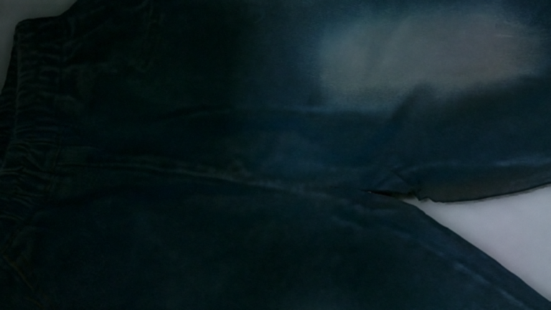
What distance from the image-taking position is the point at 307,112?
46.8 cm

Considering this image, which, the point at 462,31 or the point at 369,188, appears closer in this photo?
the point at 369,188

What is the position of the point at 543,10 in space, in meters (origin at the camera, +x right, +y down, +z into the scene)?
(0.202, -0.109, 0.474)

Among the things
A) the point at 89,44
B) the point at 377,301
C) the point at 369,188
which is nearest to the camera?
the point at 377,301

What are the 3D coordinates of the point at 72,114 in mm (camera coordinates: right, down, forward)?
(-159, -32, 489)

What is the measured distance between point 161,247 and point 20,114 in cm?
16.4

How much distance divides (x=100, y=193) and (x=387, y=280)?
21.7 cm

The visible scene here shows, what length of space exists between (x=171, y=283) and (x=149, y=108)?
0.448 ft

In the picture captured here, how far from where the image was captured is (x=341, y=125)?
45.7 cm

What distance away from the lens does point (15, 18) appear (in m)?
0.550

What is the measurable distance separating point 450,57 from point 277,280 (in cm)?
20.8

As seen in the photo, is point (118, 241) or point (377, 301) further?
point (118, 241)

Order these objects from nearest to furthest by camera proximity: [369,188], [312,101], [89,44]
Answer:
[369,188] < [312,101] < [89,44]

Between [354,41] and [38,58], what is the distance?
258mm

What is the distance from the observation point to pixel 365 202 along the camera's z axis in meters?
0.431

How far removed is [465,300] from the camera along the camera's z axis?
0.404 m

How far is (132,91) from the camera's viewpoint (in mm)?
493

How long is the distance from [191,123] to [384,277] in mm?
184

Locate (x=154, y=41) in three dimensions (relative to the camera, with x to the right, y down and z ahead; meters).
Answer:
(-0.099, -0.093, 0.512)

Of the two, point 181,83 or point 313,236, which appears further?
point 181,83

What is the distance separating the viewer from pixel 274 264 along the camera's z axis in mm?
428

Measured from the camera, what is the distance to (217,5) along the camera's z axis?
1.701 feet

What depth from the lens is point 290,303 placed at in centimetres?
41.7
